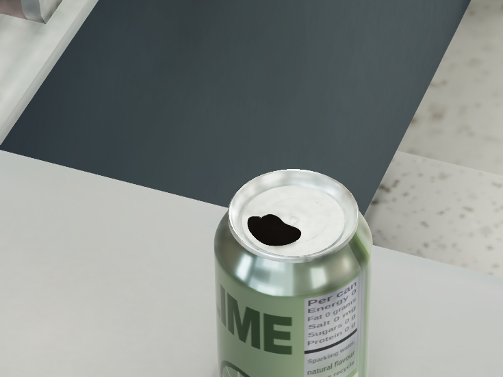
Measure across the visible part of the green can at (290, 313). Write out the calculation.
Real span ≈ 6.4 cm
Edges: (215, 313), (370, 313)
Span in pixels = 370 - 215 = 155 px
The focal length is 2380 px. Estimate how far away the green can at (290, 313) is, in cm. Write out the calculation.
Distance = focal length * real span / span in pixels = 2380 * 6.4 / 155 = 98.3 cm
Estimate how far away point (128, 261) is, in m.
1.115
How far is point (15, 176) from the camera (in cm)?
115.8
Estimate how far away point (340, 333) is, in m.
0.975
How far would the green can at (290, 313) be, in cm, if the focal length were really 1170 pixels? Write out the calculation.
Distance = focal length * real span / span in pixels = 1170 * 6.4 / 155 = 48.3 cm
